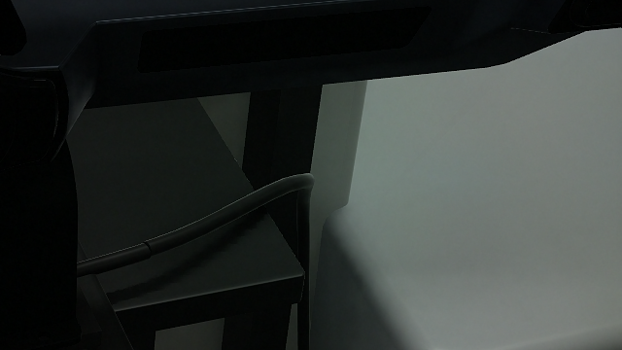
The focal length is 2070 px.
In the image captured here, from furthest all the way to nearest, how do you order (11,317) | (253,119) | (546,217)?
(546,217) → (253,119) → (11,317)

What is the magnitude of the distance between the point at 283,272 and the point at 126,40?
7.01 inches

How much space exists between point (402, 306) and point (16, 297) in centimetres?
40.1

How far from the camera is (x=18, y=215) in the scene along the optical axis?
0.760 m

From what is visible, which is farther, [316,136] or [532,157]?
[532,157]

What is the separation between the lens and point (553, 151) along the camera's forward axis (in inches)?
50.48

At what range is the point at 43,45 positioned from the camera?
711 millimetres

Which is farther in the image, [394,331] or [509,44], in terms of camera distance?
[394,331]

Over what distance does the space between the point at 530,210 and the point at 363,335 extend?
130mm

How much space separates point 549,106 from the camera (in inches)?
51.95

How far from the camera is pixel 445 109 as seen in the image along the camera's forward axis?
4.274 ft

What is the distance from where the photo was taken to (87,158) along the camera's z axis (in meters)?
0.927

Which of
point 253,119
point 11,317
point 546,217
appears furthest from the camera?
point 546,217

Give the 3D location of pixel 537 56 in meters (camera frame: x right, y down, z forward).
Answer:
(0.149, -0.078, 1.363)

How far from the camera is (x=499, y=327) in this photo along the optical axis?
1146 millimetres

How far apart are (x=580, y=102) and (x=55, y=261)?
0.613 meters

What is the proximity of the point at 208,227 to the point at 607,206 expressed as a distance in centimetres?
43.1

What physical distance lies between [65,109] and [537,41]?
20.3 centimetres

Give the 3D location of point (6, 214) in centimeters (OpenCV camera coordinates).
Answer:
(-11.1, 1.4, 75.7)

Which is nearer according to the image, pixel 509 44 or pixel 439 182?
pixel 509 44

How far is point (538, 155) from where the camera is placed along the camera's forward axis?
127.7 cm

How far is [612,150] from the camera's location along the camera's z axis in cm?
129.1

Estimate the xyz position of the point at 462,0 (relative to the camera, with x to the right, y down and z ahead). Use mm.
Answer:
(58, -66, 789)
